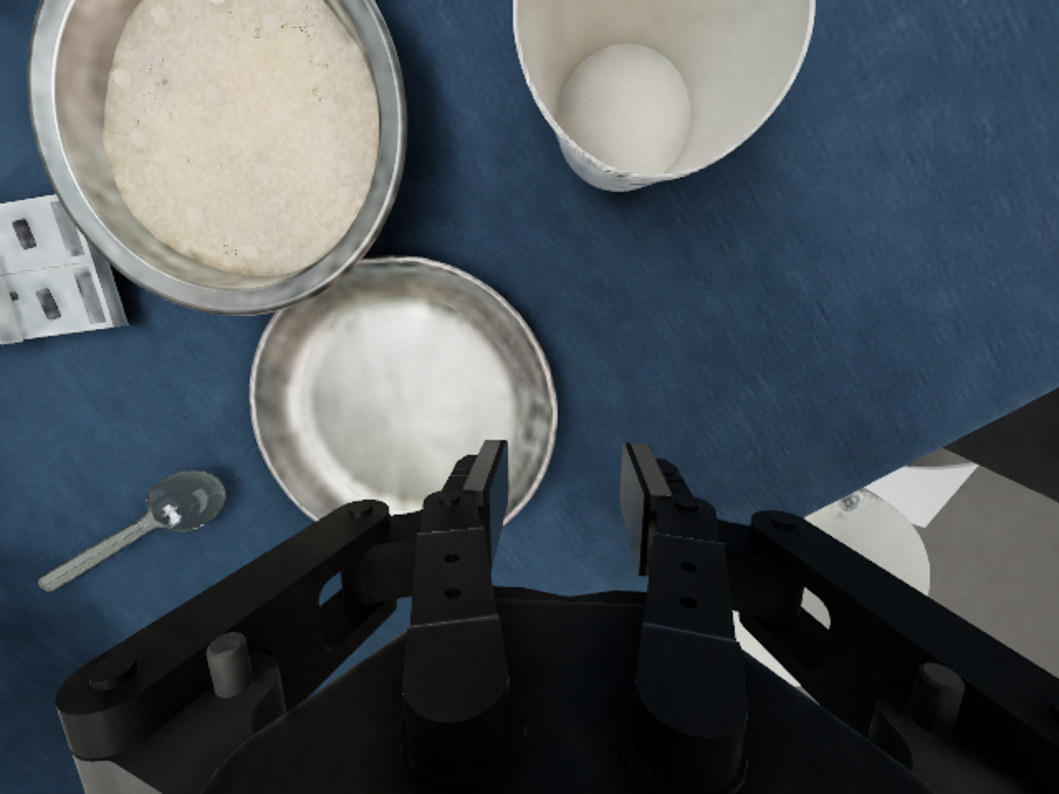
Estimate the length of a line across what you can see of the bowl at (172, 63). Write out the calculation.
True size ~ 13.4 cm
Edges: (39, 157), (405, 157)
Apparent size = 405 - 39 = 366 px
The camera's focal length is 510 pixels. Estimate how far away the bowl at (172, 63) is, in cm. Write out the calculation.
Depth = focal length * true size / apparent size = 510 * 13.4 / 366 = 18.7 cm
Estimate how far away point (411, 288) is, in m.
0.224
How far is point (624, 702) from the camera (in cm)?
6.4
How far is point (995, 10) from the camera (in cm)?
18.9
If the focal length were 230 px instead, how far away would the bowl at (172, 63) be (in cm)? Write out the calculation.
Depth = focal length * true size / apparent size = 230 * 13.4 / 366 = 8.4 cm
